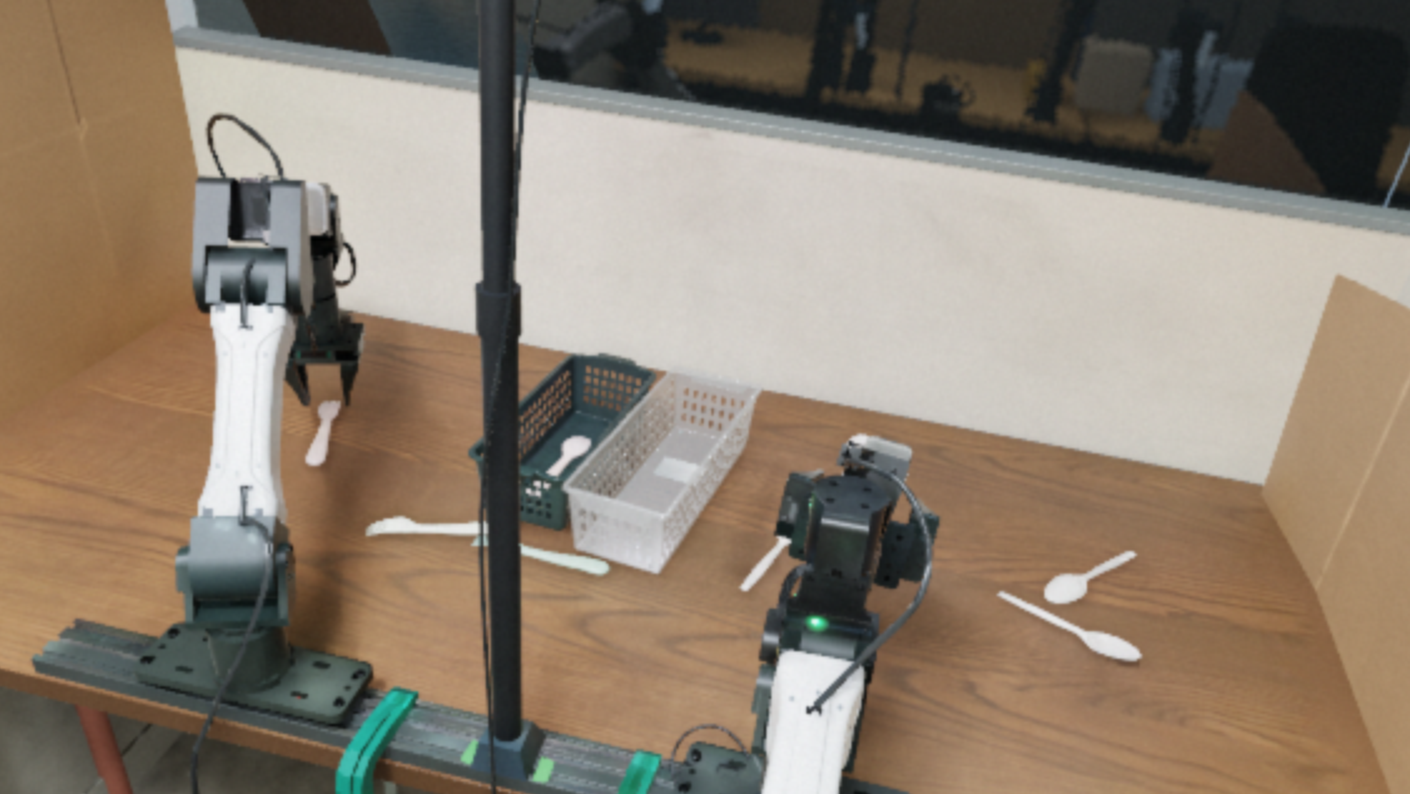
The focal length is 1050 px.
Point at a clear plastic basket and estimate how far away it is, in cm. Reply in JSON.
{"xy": [644, 512], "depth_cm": 112.6}
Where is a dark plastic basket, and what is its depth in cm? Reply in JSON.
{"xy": [569, 424], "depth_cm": 142.5}
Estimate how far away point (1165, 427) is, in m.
1.473
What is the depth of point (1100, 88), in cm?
129.5
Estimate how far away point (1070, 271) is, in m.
1.386
